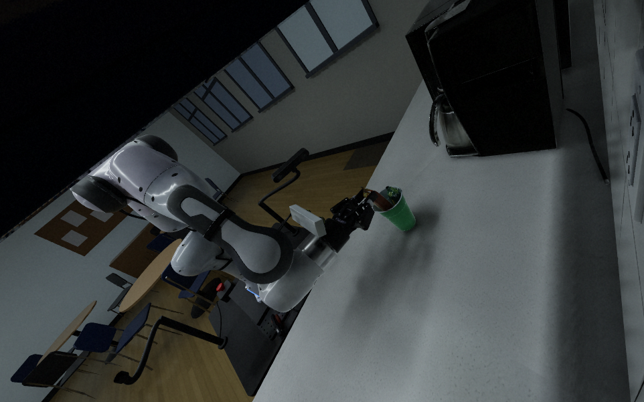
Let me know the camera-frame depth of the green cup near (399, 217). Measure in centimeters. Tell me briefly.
Looks like 59.6 cm.
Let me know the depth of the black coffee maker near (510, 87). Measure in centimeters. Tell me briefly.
Looks like 46.9 cm.
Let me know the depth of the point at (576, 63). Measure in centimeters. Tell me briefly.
Looks like 63.5 cm.
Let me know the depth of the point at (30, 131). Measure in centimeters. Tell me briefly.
Looks like 20.6 cm.
